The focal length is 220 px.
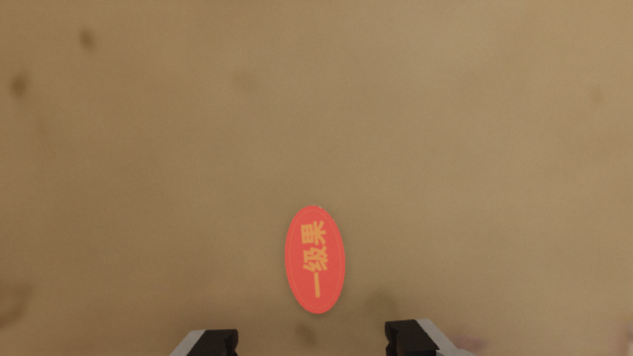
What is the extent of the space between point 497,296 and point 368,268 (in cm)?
7.7

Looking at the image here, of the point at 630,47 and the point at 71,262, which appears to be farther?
the point at 630,47

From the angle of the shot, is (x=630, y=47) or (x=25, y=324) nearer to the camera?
(x=25, y=324)

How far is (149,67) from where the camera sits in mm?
127

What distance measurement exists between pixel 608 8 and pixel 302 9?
198 mm

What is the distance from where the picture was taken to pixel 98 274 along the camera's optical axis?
0.119m

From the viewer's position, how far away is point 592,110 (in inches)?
5.38

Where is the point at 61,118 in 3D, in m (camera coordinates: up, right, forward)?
(0.034, -0.143, 0.123)

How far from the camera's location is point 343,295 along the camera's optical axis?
0.123 meters

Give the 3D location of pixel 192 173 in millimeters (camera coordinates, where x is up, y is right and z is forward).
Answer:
(3, -70, 124)

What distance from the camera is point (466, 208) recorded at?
0.425 feet

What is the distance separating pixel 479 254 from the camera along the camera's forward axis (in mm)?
128

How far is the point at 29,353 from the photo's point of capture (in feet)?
0.377

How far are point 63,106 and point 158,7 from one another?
78 millimetres

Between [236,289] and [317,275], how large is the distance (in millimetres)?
46

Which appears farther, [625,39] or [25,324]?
[625,39]

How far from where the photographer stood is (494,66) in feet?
0.445
